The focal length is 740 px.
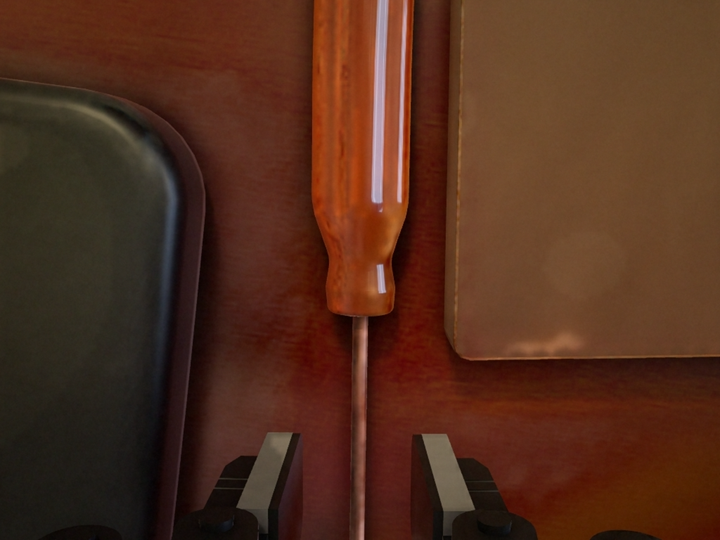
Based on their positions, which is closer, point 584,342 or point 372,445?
point 584,342

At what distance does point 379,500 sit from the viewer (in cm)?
20.3

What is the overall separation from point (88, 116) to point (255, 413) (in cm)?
8.8

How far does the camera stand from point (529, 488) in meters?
0.202

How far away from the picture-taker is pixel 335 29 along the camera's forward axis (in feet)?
0.545

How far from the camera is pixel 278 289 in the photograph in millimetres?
194

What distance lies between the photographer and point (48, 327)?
0.161 m

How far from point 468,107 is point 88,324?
0.317 feet

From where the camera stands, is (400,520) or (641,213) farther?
(400,520)

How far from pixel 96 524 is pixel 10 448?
25mm

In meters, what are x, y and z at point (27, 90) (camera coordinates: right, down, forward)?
(-0.070, -0.038, 0.156)

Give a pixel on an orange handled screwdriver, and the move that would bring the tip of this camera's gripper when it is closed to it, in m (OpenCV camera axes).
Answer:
(348, 69), offset (-0.002, -0.088, 0.018)

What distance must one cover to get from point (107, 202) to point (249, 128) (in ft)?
0.151

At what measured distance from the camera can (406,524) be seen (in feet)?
0.668

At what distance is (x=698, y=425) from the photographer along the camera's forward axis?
20.0 cm

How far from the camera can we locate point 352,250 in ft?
0.568

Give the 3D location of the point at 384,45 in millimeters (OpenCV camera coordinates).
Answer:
(6, -50, 166)
